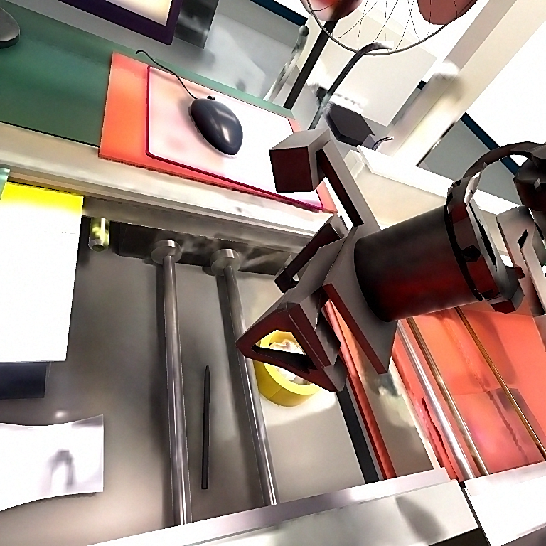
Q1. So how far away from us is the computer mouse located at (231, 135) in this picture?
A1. About 0.508 metres.

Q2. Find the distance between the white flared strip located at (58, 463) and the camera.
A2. About 0.299 metres.

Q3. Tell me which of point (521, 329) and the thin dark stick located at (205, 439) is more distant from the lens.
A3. Point (521, 329).

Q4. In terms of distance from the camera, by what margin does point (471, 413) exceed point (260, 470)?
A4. About 0.326 metres.

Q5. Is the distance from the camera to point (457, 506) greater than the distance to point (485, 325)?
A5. Nope.

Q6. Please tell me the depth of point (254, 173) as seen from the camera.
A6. About 0.517 metres.

